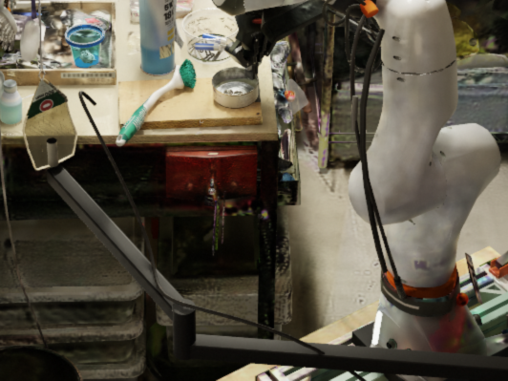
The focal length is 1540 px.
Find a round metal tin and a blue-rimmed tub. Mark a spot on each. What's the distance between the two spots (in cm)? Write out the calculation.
Round metal tin: pixel (236, 78), depth: about 289.3 cm
Blue-rimmed tub: pixel (86, 41), depth: about 298.9 cm
Offset across the image: about 30.2 cm
Depth offset = 298.9 - 289.3 = 9.6 cm
Straight-line distance = sqrt(offset across the image^2 + depth offset^2) = sqrt(30.2^2 + 9.6^2) = 31.7 cm
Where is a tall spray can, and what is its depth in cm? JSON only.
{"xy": [155, 17], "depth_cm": 288.7}
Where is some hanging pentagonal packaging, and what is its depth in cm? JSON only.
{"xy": [52, 118], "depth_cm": 275.5}
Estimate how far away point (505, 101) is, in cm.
412.8
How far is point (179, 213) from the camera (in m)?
2.920
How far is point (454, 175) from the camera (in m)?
2.300
